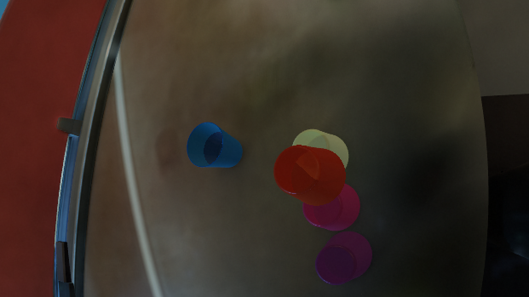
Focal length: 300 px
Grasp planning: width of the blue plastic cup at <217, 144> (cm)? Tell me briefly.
About 10.1 centimetres across.
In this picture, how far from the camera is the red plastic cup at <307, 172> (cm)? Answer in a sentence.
It's 31.6 centimetres away.
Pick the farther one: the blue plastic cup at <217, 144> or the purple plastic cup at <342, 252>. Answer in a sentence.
The blue plastic cup is farther.
